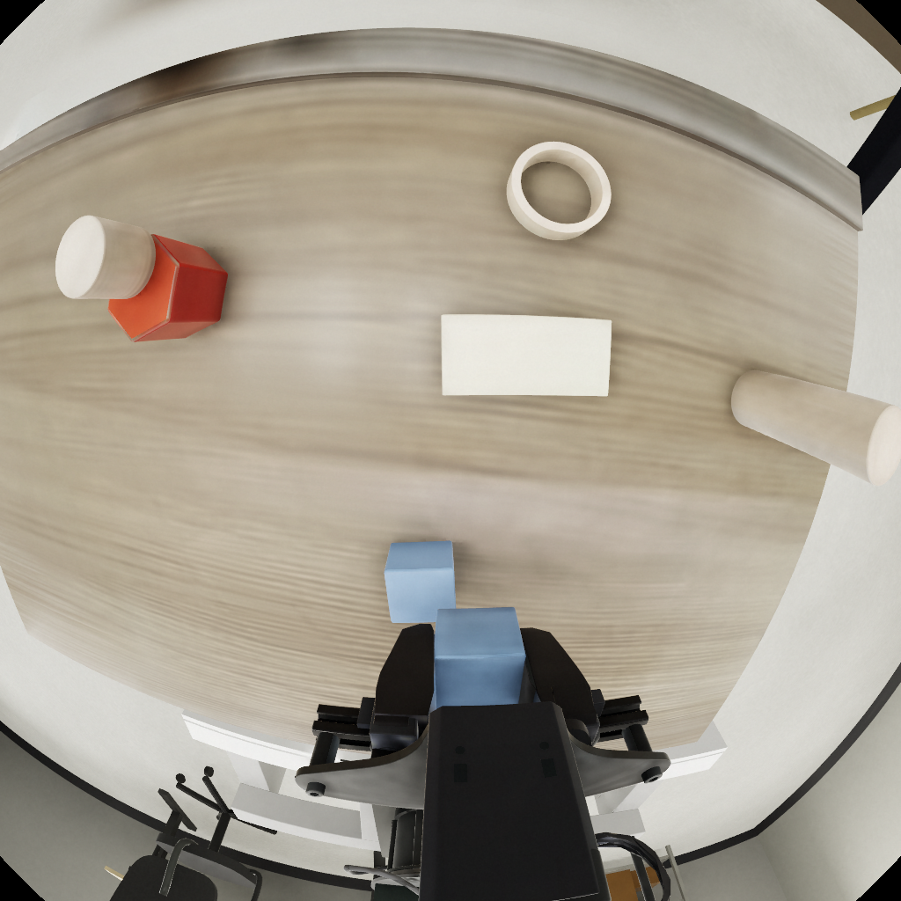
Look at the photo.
> I want the one farther from the camera, the tall wooden cylinder near column 864, row 426 or the red hexagonal block near column 186, row 284.
red hexagonal block
> Judging by the image, how wide do you think the white arch block near column 482, row 353 is, in cm? Digits only.
2.8
> Measure the short cylinder near column 84, row 265 to the white arch block near column 482, row 353, straight line. Give it in cm. Digits only.
14.2
> I'd like the distance from the camera to the white arch block near column 482, row 353. Give it in cm. Digits only.
14.1
